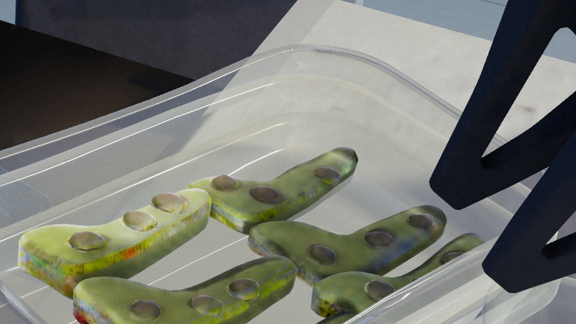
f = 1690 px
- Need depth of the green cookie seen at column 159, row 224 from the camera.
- Approx. 54.0cm.
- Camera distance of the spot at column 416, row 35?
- Approx. 76.0cm.
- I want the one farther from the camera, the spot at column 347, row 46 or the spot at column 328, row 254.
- The spot at column 347, row 46.
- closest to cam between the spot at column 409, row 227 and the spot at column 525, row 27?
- The spot at column 525, row 27.
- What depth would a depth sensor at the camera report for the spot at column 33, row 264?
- Approx. 52.5cm.
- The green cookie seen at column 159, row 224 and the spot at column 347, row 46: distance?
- Approx. 22.7cm.
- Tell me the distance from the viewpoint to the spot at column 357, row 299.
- Approx. 52.7cm.
